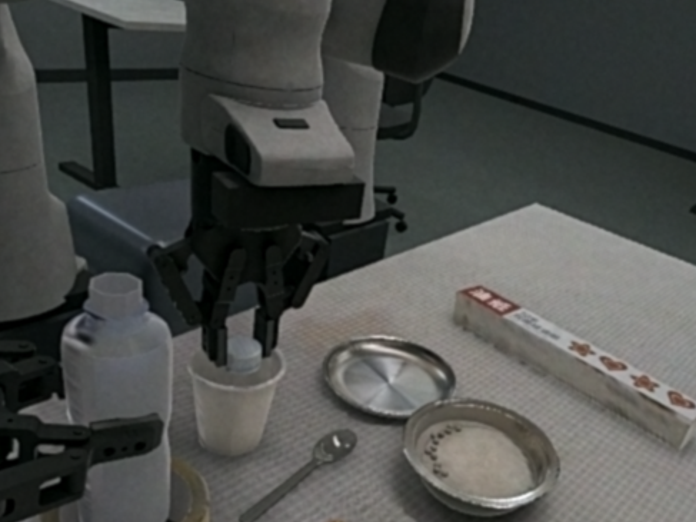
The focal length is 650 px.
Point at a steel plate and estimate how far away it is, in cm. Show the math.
Position in the image: (409, 366)
Endpoints: (324, 376), (456, 376)
Size in the image = 456 - 324 = 132 px
Physical size ≈ 13.9 cm
Distance from the camera = focal length * physical size / size in the image = 650 * 13.9 / 132 = 68.4 cm
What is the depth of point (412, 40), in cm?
43.8
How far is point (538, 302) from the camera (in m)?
0.921
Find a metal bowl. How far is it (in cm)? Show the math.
Position in the image: (536, 444)
Endpoints: (407, 421), (547, 491)
Size in the image = sqrt((547 - 407)^2 + (491 - 421)^2) = 157 px
Physical size ≈ 13.3 cm
Distance from the camera = focal length * physical size / size in the image = 650 * 13.3 / 157 = 55.1 cm
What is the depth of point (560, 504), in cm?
57.5
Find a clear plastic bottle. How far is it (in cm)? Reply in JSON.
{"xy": [120, 359], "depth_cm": 33.8}
